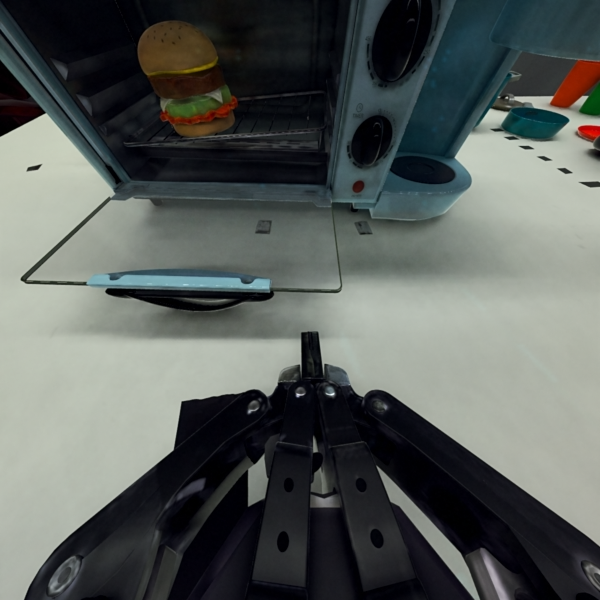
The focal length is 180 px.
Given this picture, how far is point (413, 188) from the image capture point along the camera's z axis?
0.697ft

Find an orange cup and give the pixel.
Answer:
(566,93)

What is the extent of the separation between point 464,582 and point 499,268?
0.26 metres

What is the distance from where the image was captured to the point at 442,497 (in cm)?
5.4

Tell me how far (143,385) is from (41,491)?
70 millimetres

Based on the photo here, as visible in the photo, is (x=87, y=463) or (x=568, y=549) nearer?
(x=568, y=549)

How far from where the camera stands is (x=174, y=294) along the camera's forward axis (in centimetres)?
14.5

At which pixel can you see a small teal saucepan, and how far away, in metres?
(530, 126), 0.392 metres

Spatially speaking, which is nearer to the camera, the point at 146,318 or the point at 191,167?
the point at 146,318

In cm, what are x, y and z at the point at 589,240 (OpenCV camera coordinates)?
(37.9, -7.8, 23.3)

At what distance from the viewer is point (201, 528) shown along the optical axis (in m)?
0.10

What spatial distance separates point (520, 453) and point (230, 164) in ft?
1.36

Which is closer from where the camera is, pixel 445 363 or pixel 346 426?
pixel 346 426

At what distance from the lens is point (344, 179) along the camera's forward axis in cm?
19.7

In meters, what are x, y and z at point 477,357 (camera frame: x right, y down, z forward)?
(0.154, 0.050, 0.155)

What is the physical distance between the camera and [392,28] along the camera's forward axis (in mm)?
116

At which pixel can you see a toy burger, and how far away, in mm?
(191, 81), 155 mm

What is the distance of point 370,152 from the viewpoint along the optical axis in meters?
0.16

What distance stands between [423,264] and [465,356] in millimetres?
105

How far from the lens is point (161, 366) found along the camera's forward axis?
0.15 meters
